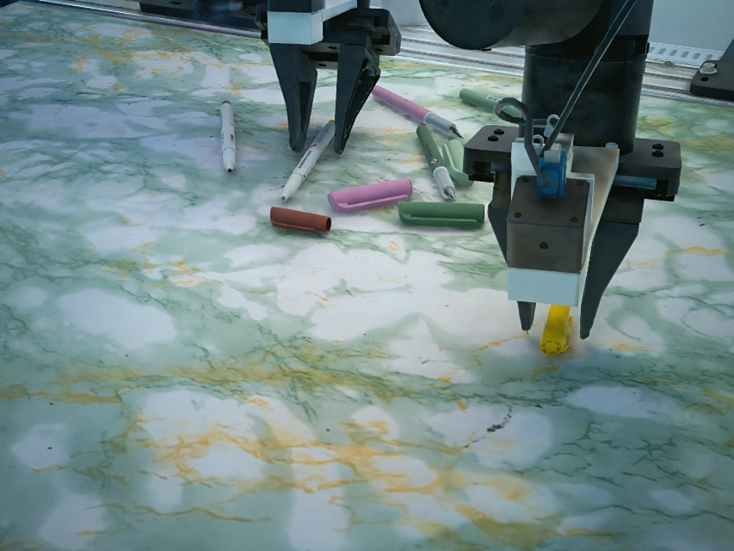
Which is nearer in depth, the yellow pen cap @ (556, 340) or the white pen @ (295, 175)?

the yellow pen cap

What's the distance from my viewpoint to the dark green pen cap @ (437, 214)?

60cm

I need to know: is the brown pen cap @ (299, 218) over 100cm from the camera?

no

